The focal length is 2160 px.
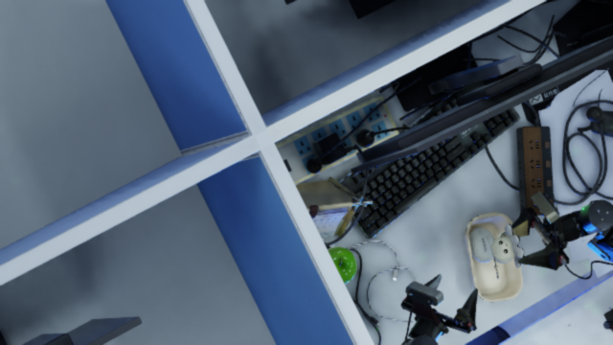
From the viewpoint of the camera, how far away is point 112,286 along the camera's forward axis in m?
4.358

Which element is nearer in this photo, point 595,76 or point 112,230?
point 112,230

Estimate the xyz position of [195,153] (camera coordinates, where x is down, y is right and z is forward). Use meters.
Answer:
(-0.037, -0.219, 4.289)

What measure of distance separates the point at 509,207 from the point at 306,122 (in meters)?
0.783

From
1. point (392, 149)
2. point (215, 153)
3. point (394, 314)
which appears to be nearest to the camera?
point (215, 153)

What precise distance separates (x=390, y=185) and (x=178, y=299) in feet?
1.679

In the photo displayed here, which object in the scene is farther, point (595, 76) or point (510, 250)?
point (595, 76)

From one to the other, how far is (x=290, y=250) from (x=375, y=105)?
21.44 inches

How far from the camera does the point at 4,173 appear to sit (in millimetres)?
4301

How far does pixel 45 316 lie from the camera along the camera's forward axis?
4307mm

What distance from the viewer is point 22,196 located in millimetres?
4310

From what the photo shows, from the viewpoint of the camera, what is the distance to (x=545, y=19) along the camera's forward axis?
15.539 ft

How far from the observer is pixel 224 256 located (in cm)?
444.4

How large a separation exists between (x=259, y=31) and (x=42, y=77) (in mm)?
473

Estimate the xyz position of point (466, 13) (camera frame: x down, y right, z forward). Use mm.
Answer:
(-330, 334, 4507)

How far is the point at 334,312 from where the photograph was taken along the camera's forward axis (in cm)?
406.8

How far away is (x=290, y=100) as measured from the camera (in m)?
4.524

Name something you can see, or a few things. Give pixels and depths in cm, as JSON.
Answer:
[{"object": "large black monitor", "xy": [452, 67], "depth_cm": 464.5}, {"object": "black cable", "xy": [590, 114], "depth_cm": 471.5}]
